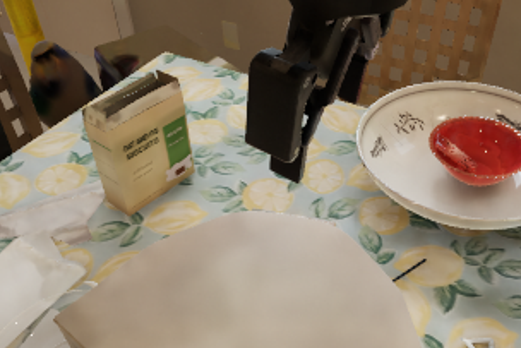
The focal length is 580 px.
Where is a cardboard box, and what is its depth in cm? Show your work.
Position in the image: (136, 148)
Endpoints: (125, 86), (159, 195)
Size in the image = √((159 − 125)² + (195 − 86)²) = 114 px
Real size ≈ 17.0 cm
Distance = focal length × real size / size in the image = 580 × 17.0 / 114 = 86.5 cm
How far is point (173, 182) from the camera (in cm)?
88.2
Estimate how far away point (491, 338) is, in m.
0.668
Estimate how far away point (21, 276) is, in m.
0.746
